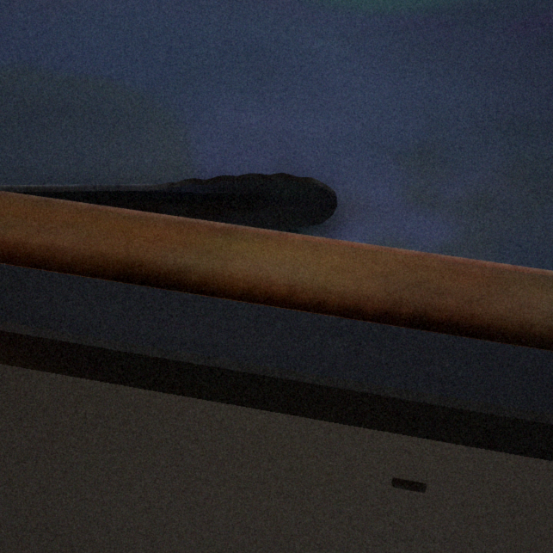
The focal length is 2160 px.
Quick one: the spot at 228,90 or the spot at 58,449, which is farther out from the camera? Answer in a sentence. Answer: The spot at 228,90 is the more distant one.
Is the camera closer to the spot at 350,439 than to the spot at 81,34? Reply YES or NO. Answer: YES
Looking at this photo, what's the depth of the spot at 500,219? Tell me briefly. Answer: Approximately 36.6 inches.
